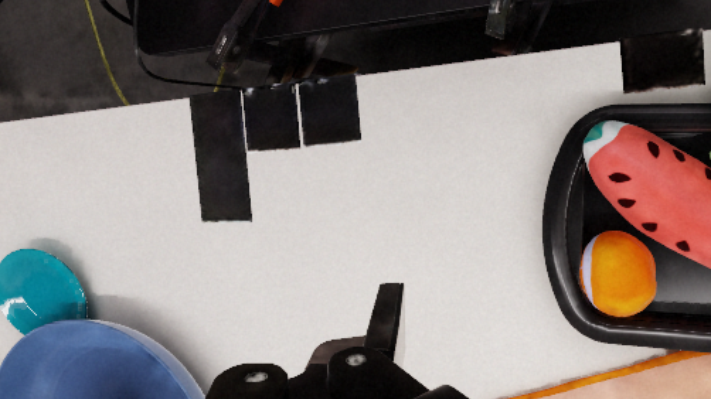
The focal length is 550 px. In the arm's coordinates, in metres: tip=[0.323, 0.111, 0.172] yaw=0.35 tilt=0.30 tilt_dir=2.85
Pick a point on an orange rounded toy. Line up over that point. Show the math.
Orange rounded toy: pixel (613, 286)
Spot straight below the gripper: (568, 207)
Error right in the image ~ 0.028 m
Error up in the image ~ -0.044 m
Image right, in the arm's axes = (cos(yaw), sin(yaw)) = (cos(0.35), sin(0.35)) = (0.939, 0.343)
Image up, in the arm's axes = (-sin(yaw), cos(yaw)) = (-0.343, 0.939)
Move = error right * image right + error up * image up = 0.028 * (0.939, 0.343) + (-0.044) * (-0.343, 0.939) = (0.041, -0.032) m
Target = tip + move = (0.323, 0.111) + (0.041, -0.032) = (0.364, 0.079) m
Length of the move = sqrt(0.041**2 + (-0.032)**2) = 0.052 m
Lined up before the move (within 0.02 m)? 0.052 >= 0.02, so no
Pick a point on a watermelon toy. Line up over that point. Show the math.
Watermelon toy: pixel (697, 220)
Spot straight below the gripper: (568, 207)
Error right in the image ~ 0.073 m
Error up in the image ~ -0.003 m
Image right, in the arm's axes = (cos(yaw), sin(yaw)) = (cos(0.35), sin(0.35)) = (0.939, 0.343)
Image up, in the arm's axes = (-sin(yaw), cos(yaw)) = (-0.343, 0.939)
Move = error right * image right + error up * image up = 0.073 * (0.939, 0.343) + (-0.003) * (-0.343, 0.939) = (0.070, 0.022) m
Target = tip + move = (0.323, 0.111) + (0.070, 0.022) = (0.393, 0.133) m
Length of the move = sqrt(0.070**2 + 0.022**2) = 0.073 m
Lined up before the move (within 0.02 m)? 0.073 >= 0.02, so no
